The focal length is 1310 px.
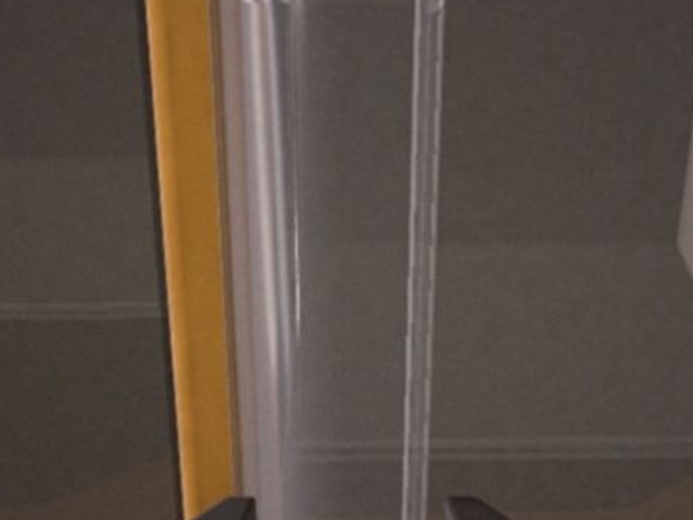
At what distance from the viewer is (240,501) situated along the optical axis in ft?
0.367

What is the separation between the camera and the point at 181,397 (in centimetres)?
16.9

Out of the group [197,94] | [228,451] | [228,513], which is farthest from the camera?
[228,451]

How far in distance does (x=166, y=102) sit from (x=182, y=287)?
24 millimetres

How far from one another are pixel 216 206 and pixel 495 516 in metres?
0.063

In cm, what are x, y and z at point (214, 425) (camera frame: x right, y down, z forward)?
(-1.7, 2.1, 17.0)

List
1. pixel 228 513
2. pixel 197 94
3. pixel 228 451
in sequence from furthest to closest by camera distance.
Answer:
pixel 228 451 → pixel 197 94 → pixel 228 513

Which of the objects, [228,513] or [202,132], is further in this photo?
[202,132]

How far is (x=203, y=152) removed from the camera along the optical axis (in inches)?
5.97

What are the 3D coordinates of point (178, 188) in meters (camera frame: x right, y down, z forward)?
(-0.020, -0.008, 0.154)

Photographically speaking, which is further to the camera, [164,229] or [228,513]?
[164,229]

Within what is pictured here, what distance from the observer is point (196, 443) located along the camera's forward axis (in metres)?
0.172

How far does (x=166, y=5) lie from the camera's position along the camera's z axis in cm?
14.3

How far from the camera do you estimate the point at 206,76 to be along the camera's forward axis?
14.7cm

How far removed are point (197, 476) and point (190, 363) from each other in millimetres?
18

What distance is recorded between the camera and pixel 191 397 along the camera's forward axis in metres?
0.168

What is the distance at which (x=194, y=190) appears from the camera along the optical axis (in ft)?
0.505

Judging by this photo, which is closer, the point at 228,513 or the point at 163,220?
the point at 228,513

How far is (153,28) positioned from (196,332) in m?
0.039

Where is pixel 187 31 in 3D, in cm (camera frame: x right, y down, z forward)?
(-1.8, -2.5, 14.5)

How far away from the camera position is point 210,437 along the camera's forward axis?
171mm

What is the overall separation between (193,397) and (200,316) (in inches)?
0.49

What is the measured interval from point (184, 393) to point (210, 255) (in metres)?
0.021
